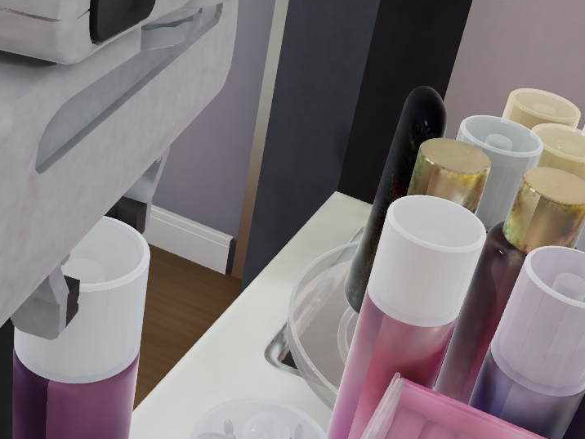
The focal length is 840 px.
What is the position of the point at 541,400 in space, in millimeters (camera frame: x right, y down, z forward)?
(121, 88, 401)

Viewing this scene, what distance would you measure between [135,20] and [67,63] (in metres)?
0.028

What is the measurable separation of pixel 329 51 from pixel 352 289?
1.244 feet

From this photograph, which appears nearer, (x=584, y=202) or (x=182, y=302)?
(x=584, y=202)

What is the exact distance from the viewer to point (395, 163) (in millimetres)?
546

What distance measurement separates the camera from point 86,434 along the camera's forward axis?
33.9cm

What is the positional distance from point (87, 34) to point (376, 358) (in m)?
0.273

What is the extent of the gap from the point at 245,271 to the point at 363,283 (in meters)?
0.559

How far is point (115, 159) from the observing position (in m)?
0.267

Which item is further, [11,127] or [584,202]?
[584,202]

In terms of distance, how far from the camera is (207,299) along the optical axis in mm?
1835

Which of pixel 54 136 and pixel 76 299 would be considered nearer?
pixel 54 136

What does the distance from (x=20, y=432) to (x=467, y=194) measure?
24.4cm

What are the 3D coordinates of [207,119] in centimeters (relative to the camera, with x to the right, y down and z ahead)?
(-17.8, -20.9, 177.9)

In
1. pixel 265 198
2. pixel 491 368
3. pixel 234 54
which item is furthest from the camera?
pixel 234 54

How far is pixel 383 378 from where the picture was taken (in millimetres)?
426

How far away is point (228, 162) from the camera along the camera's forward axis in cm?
180.3

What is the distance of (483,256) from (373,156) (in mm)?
503

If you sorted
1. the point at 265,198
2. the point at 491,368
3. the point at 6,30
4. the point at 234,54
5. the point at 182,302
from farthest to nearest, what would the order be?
1. the point at 182,302
2. the point at 234,54
3. the point at 265,198
4. the point at 491,368
5. the point at 6,30

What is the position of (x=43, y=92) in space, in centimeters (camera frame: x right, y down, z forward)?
(-5.5, -2.8, 19.1)

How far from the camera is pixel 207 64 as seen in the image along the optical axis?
33.7 cm

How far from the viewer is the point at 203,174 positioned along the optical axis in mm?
1844

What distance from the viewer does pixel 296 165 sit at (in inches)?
39.36
